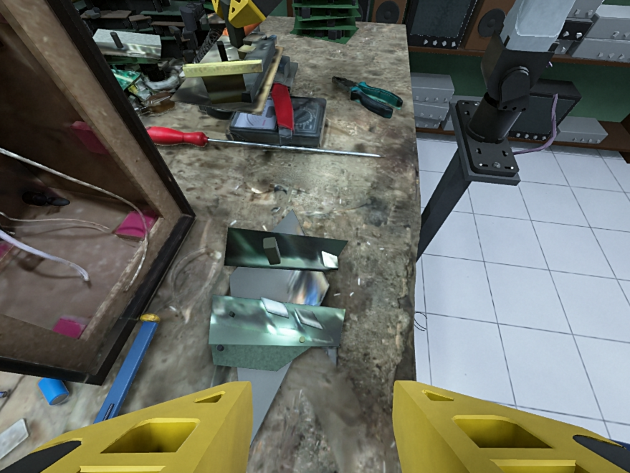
[INFO] spatial distance the blue desoldering pump located at <129, 370> to the long red screwdriver located at <160, 133>: 358 mm
[INFO] which farther the spot at pixel <590, 277> vs the red utility knife located at <277, 97>: the spot at pixel <590, 277>
[INFO] 3D distance between the red utility knife located at <277, 97> and the flat grey panel located at <287, 284>: 324 mm
[INFO] closer to camera (the flat grey panel located at <287, 284> vs the long red screwdriver located at <160, 133>): the flat grey panel
[INFO] the blue desoldering pump located at <129, 370> distance to camera: 260 mm
